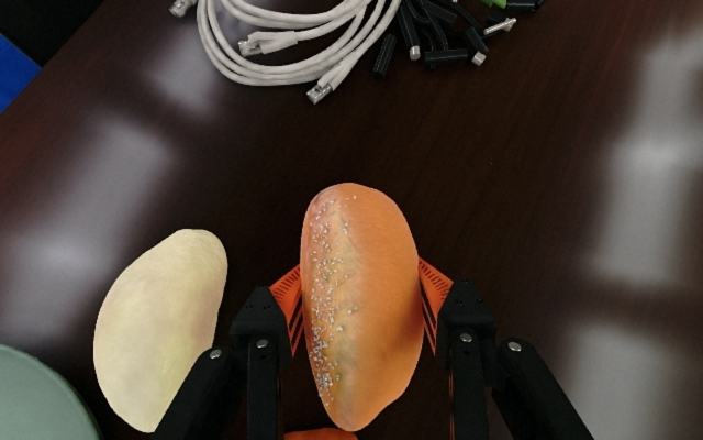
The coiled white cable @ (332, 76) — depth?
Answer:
about 25.2 centimetres
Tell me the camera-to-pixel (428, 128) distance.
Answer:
about 25.8 centimetres
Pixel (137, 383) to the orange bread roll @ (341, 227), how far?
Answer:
about 14.9 centimetres
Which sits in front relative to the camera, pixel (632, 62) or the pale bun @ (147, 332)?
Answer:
the pale bun @ (147, 332)
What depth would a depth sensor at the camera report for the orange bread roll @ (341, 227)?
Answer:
about 16.2 centimetres
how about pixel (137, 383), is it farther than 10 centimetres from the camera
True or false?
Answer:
true
